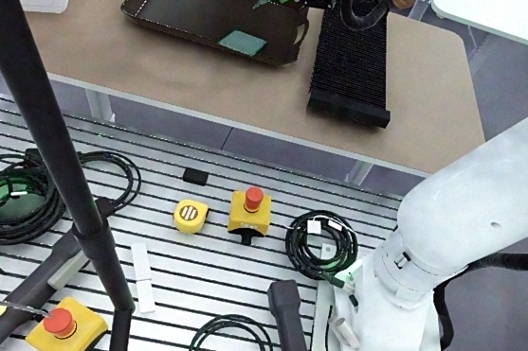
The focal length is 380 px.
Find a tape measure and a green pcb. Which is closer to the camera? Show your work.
Tape measure: pixel (187, 212), depth ≈ 73.3 cm
Green pcb: pixel (231, 43), depth ≈ 83.7 cm
Compare the depths: 73.3 < 83.7
Closer: tape measure
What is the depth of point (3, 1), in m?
0.149
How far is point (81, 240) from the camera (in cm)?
30.6
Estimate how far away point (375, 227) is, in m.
0.866
